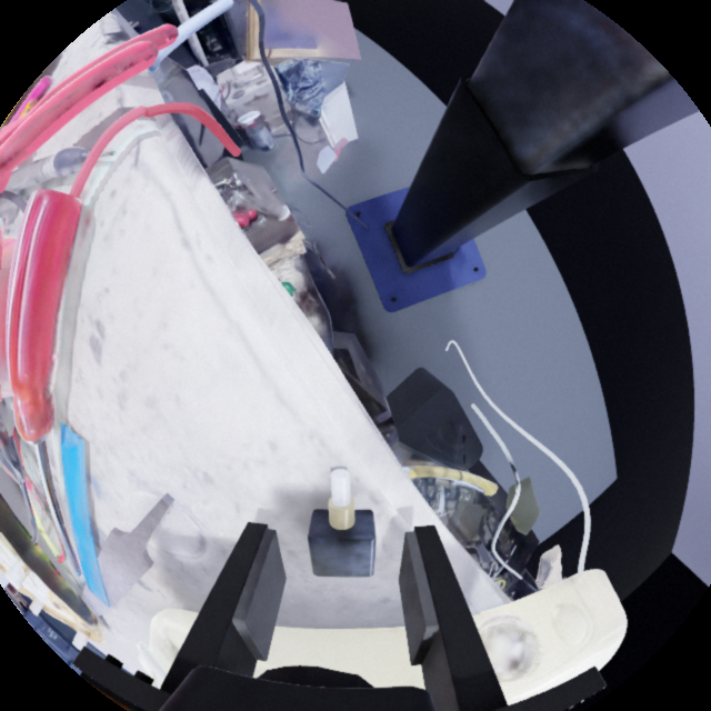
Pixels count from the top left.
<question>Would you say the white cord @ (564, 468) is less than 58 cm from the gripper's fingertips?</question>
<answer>Yes</answer>
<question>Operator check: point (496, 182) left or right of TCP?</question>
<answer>Going by the photo, right.</answer>
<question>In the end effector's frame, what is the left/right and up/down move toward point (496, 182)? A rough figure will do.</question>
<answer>The gripper should go 18 cm right and 25 cm up.</answer>
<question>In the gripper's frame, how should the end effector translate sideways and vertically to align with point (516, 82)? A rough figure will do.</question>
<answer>In the end effector's frame, pointing the fingers straight at point (516, 82) calls for a shift of 16 cm right and 32 cm up.</answer>
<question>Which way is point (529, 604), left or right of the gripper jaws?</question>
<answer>From what I can see, right.</answer>
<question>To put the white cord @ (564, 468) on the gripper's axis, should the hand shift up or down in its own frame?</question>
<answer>It's down.</answer>
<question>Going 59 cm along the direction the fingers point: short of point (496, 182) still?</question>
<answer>No</answer>
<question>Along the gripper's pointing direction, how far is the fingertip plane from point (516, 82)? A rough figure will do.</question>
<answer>Approx. 13 cm.</answer>
